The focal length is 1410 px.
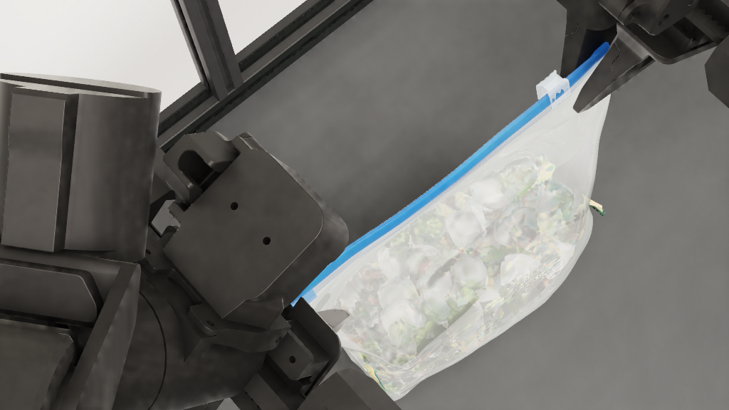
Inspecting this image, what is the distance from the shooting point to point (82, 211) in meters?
0.479

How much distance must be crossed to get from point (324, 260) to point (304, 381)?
5.9 cm

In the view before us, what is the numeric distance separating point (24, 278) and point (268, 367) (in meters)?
0.148

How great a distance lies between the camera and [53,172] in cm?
46.6

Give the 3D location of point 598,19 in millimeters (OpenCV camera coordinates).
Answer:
(94, -75, 571)

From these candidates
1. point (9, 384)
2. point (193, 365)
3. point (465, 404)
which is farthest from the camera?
point (465, 404)

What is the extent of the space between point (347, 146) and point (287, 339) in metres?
0.314

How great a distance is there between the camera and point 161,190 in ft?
1.968

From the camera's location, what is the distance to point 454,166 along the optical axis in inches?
34.05

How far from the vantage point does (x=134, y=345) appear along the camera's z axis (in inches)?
19.98

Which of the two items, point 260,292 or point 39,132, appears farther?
point 260,292

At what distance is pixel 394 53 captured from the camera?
89.9 centimetres

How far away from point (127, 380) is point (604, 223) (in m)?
0.411

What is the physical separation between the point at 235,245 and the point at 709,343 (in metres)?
0.368

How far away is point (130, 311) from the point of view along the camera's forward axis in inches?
18.38

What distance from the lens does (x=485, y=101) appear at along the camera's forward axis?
2.890 feet

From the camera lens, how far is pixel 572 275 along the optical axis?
83.2 cm

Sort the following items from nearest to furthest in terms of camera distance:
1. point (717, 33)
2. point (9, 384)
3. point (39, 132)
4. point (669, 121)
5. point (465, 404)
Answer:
1. point (9, 384)
2. point (39, 132)
3. point (717, 33)
4. point (465, 404)
5. point (669, 121)

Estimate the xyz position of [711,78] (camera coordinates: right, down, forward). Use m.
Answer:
(0.146, -0.053, 0.593)

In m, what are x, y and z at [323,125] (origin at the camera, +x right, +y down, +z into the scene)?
(-0.026, -0.050, 0.882)

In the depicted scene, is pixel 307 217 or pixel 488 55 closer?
pixel 307 217

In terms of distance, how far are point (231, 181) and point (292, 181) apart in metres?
0.026

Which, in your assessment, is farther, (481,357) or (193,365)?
(481,357)
